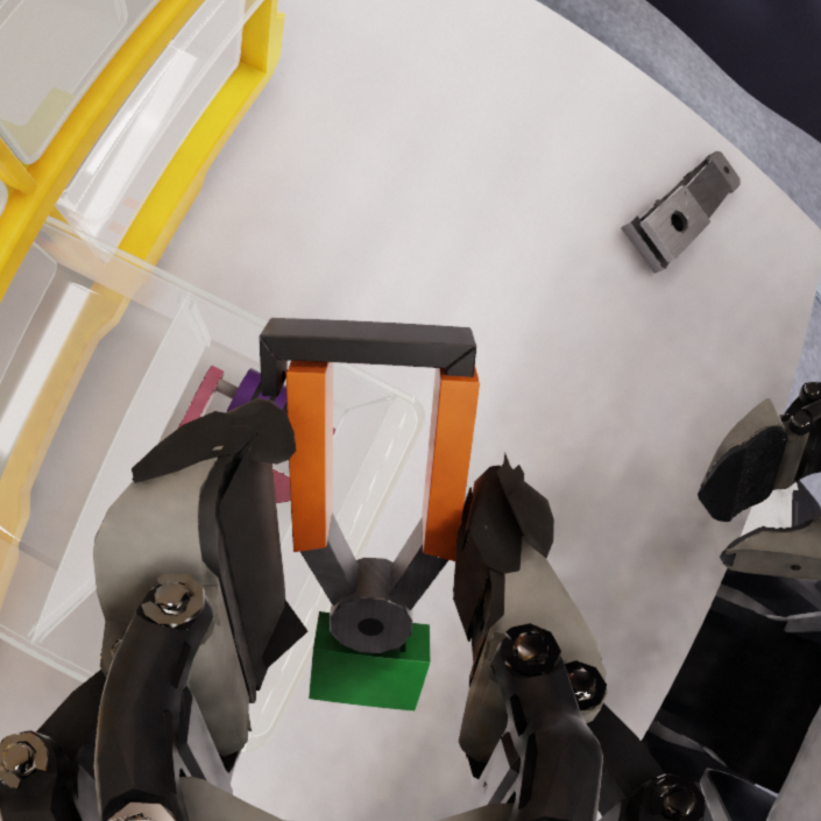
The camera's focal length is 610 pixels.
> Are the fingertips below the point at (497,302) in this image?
Yes.
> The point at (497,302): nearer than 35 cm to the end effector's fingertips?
Yes
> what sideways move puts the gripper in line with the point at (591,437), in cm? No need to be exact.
In the left-right direction, the point at (591,437) is displaced from the claw by 10 cm right.
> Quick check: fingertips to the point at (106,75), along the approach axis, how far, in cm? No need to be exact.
Counting only the direction the gripper points, the point at (106,75) is ahead of the jaw tips by 7 cm.
